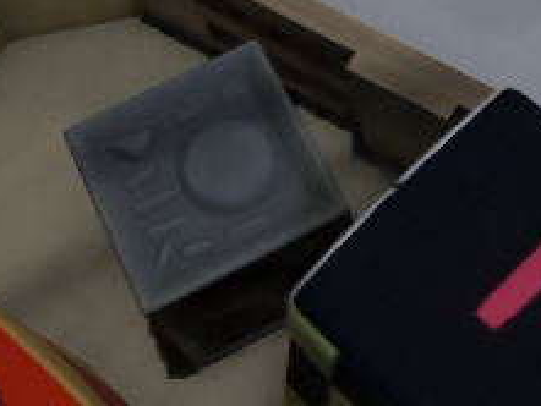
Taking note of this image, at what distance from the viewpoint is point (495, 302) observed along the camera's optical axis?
21.1cm

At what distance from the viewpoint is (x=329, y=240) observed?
0.913 ft

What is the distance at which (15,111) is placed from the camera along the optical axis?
13.80 inches

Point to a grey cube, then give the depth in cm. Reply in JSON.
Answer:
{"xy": [175, 191], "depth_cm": 27.3}

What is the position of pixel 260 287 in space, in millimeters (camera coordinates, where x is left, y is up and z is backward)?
(2, -21, -278)

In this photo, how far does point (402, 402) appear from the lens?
203 millimetres

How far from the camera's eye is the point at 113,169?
0.917ft

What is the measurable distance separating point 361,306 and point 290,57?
118mm

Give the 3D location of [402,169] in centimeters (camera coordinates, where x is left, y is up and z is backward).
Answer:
(-3.9, 1.0, -31.8)

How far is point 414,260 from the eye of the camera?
217 mm

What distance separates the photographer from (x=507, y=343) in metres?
0.206

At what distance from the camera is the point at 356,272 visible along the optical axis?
0.710 feet

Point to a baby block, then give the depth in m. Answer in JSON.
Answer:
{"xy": [463, 338], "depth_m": 0.207}
